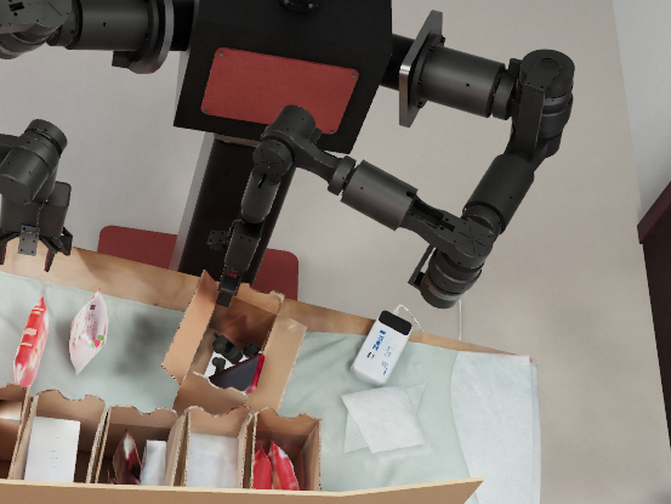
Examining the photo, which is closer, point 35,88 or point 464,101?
point 464,101

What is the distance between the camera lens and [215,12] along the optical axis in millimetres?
2069

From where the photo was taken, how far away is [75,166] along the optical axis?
3.163 meters

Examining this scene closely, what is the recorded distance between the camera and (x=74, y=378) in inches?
89.59

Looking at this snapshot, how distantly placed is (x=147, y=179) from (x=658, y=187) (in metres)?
1.301

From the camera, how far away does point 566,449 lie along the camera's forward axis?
3.063 m

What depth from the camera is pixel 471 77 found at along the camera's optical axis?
217.5cm

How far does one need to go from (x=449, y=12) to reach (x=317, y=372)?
1.667 metres

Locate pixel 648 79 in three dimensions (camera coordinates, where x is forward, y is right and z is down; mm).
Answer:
(3618, 834, -460)

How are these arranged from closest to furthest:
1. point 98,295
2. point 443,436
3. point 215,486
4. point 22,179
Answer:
point 22,179
point 215,486
point 98,295
point 443,436

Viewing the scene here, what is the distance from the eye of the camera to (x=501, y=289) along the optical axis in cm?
327.2

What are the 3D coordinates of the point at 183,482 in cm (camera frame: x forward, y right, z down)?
(201.3, -23.1, 35.1)

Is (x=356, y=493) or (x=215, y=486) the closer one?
(x=356, y=493)

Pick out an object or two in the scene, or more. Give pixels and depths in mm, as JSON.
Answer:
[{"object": "pink packet", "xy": [89, 338], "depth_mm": 2209}, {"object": "large translucent sheet", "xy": [495, 435], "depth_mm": 2416}, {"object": "white power bank", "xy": [374, 360], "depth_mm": 2414}]

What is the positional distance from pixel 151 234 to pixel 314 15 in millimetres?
1074

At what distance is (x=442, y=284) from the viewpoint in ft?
6.609

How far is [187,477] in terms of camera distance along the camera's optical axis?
2.015 metres

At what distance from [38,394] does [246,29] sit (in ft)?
2.138
